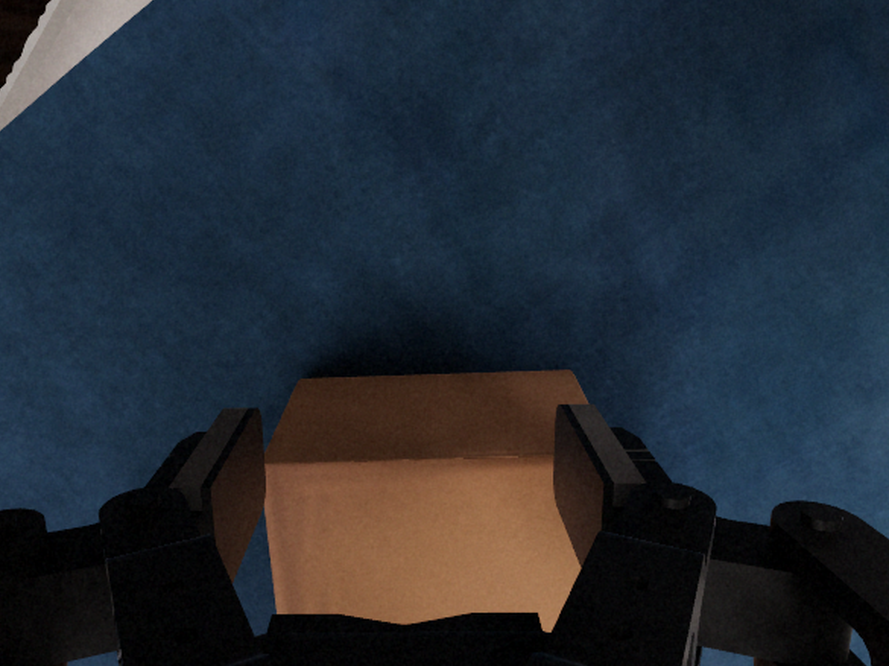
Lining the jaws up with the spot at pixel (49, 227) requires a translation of 0.111 meters to the left and 0.034 meters up.
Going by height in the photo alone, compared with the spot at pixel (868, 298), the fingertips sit lower.
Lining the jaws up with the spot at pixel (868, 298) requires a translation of 0.140 meters to the right and 0.013 meters up.
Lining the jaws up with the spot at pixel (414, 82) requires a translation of 0.001 meters to the right and 0.076 meters up.
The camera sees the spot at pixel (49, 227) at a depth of 0.230 meters.
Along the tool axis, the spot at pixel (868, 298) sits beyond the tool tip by 0.083 meters.
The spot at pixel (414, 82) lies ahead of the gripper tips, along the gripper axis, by 0.084 meters.
